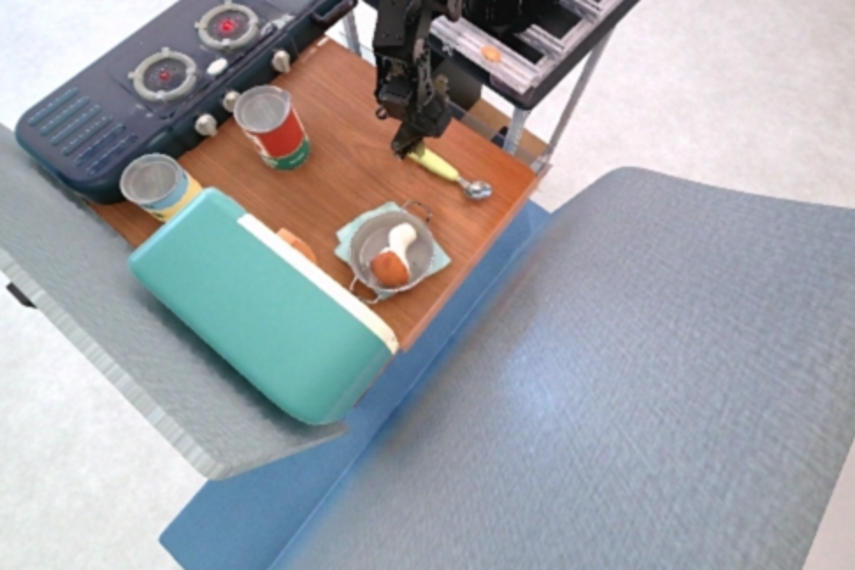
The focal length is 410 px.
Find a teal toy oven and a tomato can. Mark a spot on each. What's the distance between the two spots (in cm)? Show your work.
Teal toy oven: pixel (308, 335), depth ≈ 31.8 cm
Tomato can: pixel (269, 132), depth ≈ 47.0 cm
Offset across the image ≈ 22.7 cm
Depth offset = 47.0 − 31.8 = 15.2 cm
Distance = √(offset across the image² + depth offset²) = √(22.7² + 15.2²) = 27.3 cm
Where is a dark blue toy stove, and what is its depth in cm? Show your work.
Position in the image: (188, 58)
Edges: (151, 19), (226, 120)
Size in pixels = √((226 − 151)² + (120 − 19)²) = 126 px
Physical size ≈ 18.1 cm
Distance = focal length × physical size / size in pixels = 410 × 18.1 / 126 = 58.9 cm
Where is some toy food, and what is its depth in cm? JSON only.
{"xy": [388, 263], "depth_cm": 44.5}
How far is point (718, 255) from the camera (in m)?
0.408
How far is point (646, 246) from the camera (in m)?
0.454
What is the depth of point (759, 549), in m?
0.266
